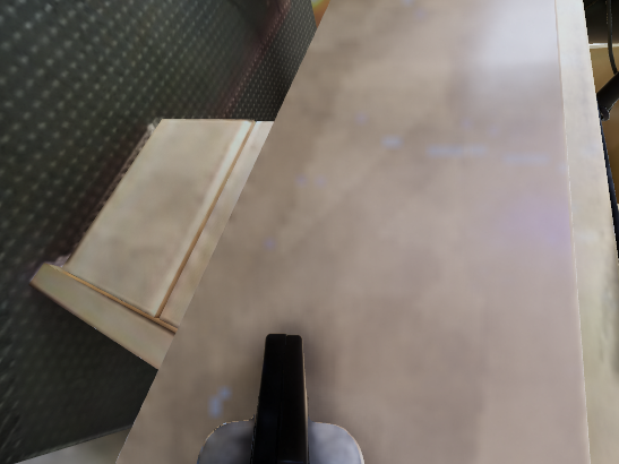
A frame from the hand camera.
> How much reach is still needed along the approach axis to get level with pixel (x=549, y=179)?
Estimated 2.3 cm.
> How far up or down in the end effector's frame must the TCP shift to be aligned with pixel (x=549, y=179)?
In the end effector's frame, the vertical correction needed to align with pixel (x=549, y=179) is 5.9 cm up.
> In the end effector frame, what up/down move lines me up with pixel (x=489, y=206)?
Target offset 4.8 cm up.
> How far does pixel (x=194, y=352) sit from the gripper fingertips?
The fingertips are 4.5 cm from pixel (x=194, y=352).
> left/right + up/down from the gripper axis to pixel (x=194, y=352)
Move the gripper 3.9 cm left and 1.5 cm down.
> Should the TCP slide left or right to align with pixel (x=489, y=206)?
Hmm, right.
